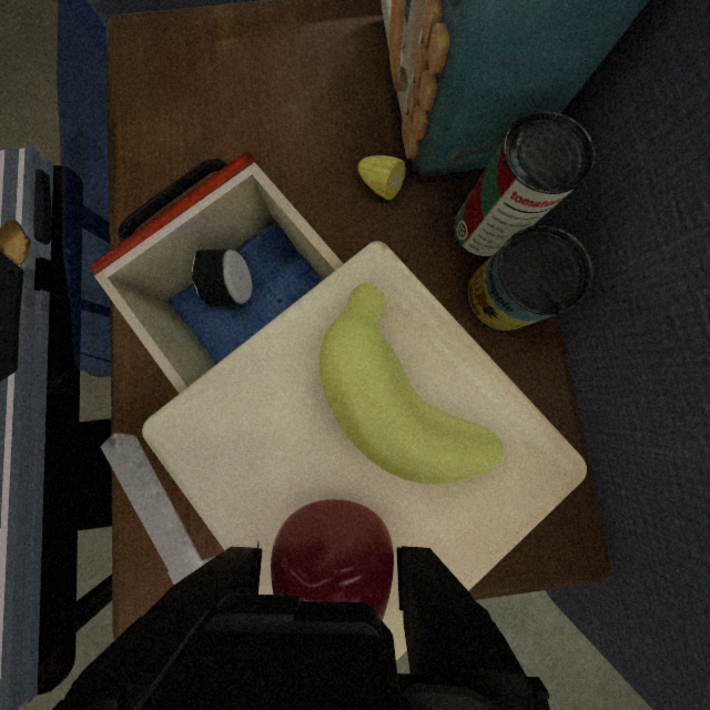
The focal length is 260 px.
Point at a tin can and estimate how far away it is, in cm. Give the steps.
Position in the image: (537, 292)
Opposite edges: (499, 249), (559, 313)
Span in pixels = √((559 − 499)² + (313 − 249)²) = 88 px
Physical span ≈ 6.0 cm
Depth = focal length × physical span / span in pixels = 260 × 6.0 / 88 = 17.7 cm
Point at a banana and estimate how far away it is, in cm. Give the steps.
Position in the image: (375, 426)
Opposite edges: (331, 323), (458, 481)
Span in pixels = √((458 − 331)² + (481 − 323)²) = 203 px
Physical span ≈ 7.5 cm
Depth = focal length × physical span / span in pixels = 260 × 7.5 / 203 = 9.6 cm
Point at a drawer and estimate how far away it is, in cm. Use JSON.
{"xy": [234, 217], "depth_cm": 16.6}
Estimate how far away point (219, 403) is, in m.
0.12
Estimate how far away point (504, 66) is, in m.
0.15
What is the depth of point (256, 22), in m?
0.27
